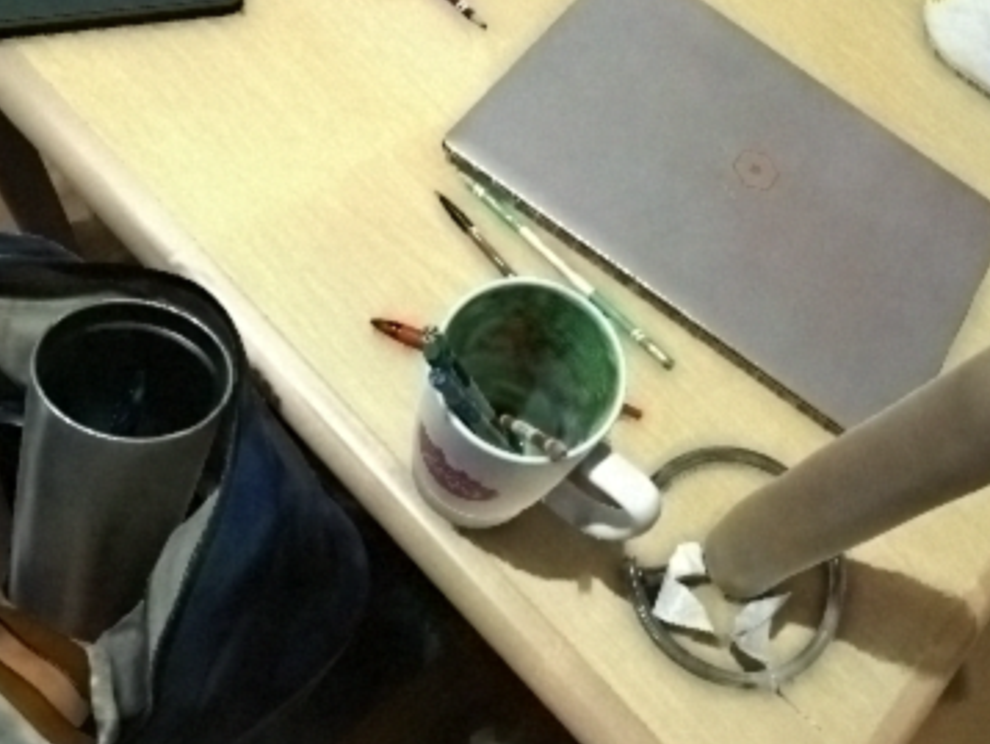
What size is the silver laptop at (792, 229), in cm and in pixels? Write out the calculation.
Physical span ≈ 34.4 cm
Edges: (530, 44), (953, 342)
Span in pixels = √((953 - 530)² + (342 - 44)²) = 517 px
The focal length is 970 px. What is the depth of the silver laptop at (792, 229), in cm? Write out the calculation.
Depth = focal length · physical span / span in pixels = 970 · 34.4 / 517 = 64.5 cm
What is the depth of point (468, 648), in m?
1.23
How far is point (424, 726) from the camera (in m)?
1.18
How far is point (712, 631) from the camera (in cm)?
50.9
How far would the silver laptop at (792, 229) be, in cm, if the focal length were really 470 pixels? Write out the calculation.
Depth = focal length · physical span / span in pixels = 470 · 34.4 / 517 = 31.3 cm
